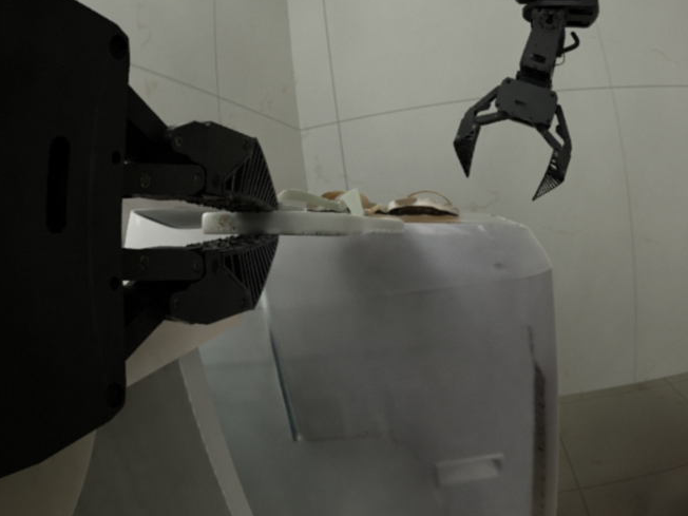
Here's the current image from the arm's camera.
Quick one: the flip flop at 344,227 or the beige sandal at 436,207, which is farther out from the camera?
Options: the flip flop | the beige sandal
the beige sandal
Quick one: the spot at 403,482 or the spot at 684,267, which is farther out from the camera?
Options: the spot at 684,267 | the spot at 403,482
the spot at 684,267
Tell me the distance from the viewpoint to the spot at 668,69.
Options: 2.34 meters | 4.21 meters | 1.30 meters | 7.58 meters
1.30 meters
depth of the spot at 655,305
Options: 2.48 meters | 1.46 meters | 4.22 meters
1.46 meters
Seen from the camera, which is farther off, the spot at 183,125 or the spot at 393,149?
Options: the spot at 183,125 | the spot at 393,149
the spot at 393,149
